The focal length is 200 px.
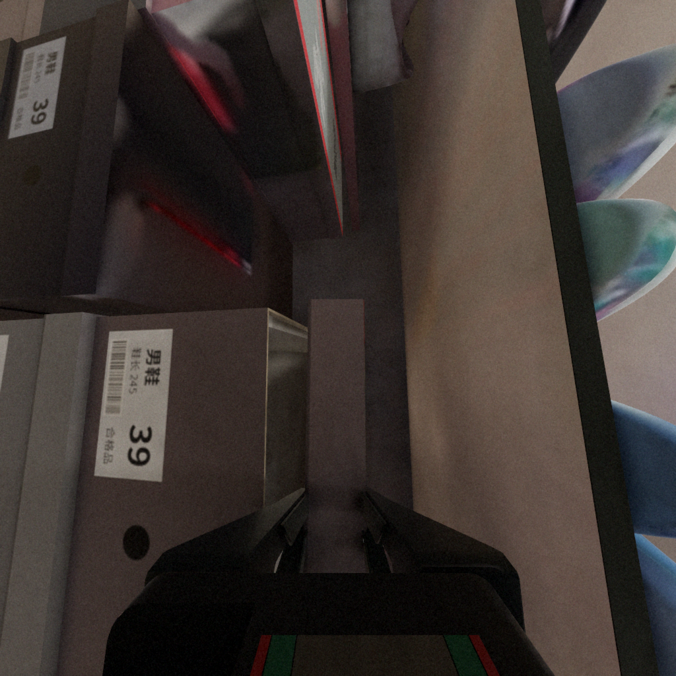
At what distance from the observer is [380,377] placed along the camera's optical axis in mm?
728

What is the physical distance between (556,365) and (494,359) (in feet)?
0.235

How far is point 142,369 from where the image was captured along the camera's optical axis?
0.380ft

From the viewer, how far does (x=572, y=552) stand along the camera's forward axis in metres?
0.138

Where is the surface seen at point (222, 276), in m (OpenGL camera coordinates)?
(-0.139, 0.074, -0.238)

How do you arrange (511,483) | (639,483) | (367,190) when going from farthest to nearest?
(367,190) → (511,483) → (639,483)

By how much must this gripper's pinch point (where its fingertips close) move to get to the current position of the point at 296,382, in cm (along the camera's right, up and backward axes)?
(-3.8, 4.9, -7.6)

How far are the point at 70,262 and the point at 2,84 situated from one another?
18.8 cm

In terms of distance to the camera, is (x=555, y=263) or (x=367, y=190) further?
(x=367, y=190)

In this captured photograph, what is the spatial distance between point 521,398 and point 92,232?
14.08 inches

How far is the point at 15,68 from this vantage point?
0.539 ft

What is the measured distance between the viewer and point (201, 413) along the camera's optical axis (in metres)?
0.108

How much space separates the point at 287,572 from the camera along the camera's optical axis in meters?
0.080

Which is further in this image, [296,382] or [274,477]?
[296,382]

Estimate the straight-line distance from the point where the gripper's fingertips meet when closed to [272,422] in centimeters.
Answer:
6.5

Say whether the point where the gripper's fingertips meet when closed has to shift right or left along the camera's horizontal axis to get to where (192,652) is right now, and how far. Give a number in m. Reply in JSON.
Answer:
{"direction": "left", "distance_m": 0.024}

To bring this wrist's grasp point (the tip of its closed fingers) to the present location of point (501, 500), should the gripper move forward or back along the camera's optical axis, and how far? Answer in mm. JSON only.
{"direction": "forward", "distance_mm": 104}

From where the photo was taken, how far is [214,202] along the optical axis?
22.8cm

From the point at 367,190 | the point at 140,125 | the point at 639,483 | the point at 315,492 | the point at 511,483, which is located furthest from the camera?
the point at 367,190

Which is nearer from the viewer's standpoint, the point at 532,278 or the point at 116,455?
the point at 116,455

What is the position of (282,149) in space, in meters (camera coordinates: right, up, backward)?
(-0.076, 0.260, -0.272)

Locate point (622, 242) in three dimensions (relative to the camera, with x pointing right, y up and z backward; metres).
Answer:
(0.188, 0.063, -0.130)

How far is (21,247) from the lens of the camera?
0.467ft

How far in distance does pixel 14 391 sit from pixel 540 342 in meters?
0.369

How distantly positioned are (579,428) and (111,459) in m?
0.291

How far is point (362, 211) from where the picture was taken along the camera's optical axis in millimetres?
803

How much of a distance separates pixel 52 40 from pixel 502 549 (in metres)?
0.628
